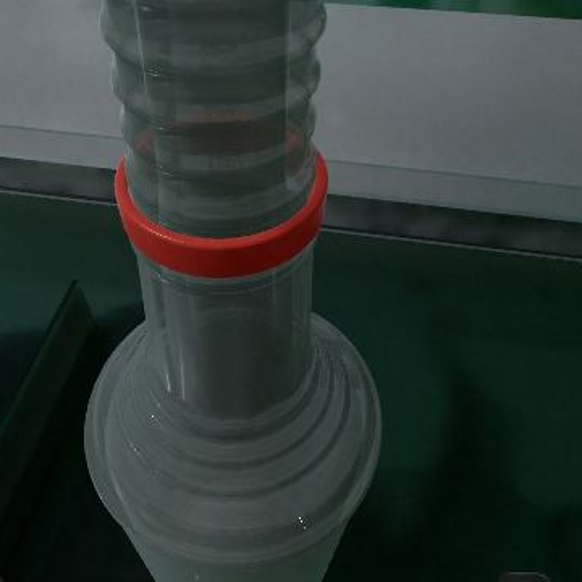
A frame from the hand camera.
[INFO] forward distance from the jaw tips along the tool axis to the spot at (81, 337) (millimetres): 170
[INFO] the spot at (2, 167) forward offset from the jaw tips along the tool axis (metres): 0.29
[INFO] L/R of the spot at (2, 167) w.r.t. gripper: left
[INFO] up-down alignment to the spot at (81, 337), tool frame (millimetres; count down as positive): 53
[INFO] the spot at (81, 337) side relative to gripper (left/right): left
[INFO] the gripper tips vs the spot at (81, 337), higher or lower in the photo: lower
